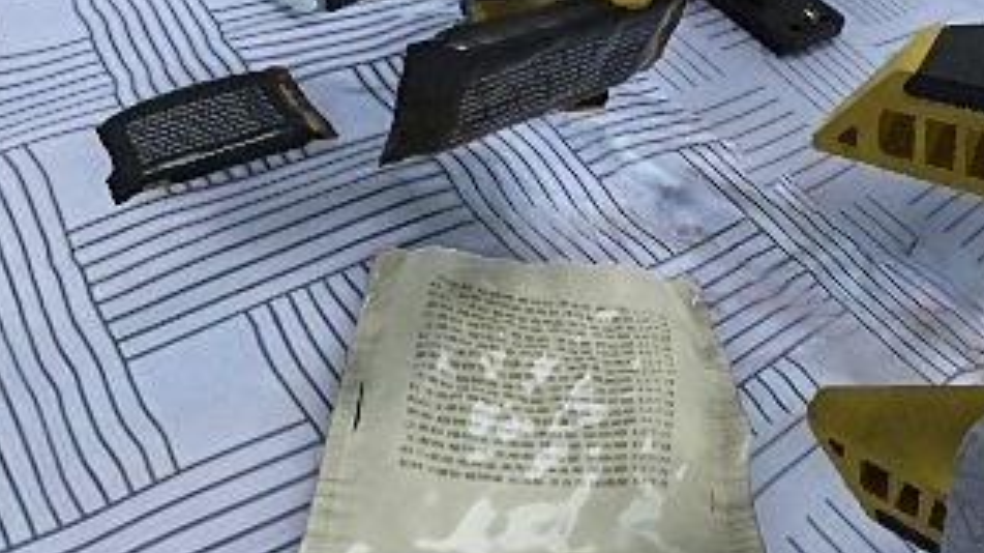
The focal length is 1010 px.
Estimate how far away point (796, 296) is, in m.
0.476
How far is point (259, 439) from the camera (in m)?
0.348
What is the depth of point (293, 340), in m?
0.387
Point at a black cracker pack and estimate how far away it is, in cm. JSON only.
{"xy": [566, 57], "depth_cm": 32.4}
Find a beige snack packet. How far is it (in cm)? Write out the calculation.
Position in the image: (516, 430)
Endpoints: (335, 406), (750, 433)
Apparent size = √((750 − 335)² + (433 − 406)²) = 416 px
True size ≈ 15.5 cm
Depth = focal length × true size ÷ apparent size = 1010 × 15.5 ÷ 416 = 37.6 cm
